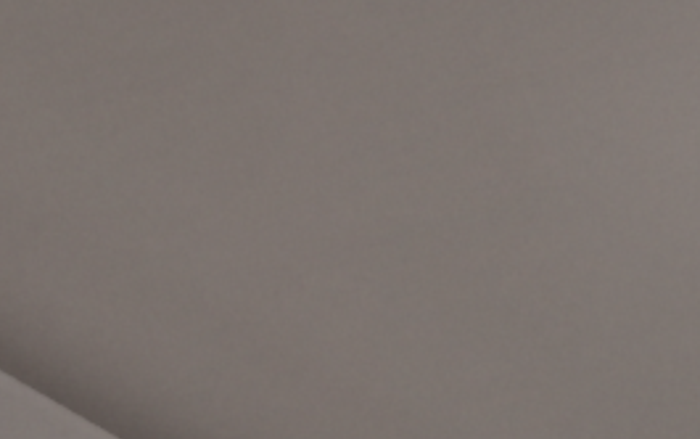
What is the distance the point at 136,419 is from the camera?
0.477ft

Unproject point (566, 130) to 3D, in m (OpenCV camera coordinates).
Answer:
(0.020, -0.008, 0.152)

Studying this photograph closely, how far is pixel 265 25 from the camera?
0.157 m

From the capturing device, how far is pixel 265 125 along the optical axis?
15.4 cm

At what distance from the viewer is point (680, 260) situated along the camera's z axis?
148 mm

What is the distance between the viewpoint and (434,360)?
146 mm

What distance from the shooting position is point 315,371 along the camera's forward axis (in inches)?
5.75

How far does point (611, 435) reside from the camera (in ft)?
0.471

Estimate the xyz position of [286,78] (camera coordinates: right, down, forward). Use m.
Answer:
(-0.006, -0.013, 0.155)

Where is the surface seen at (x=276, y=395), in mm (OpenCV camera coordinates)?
(-7, 16, 146)

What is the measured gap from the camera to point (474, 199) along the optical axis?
151mm

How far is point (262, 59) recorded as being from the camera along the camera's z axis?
0.511ft
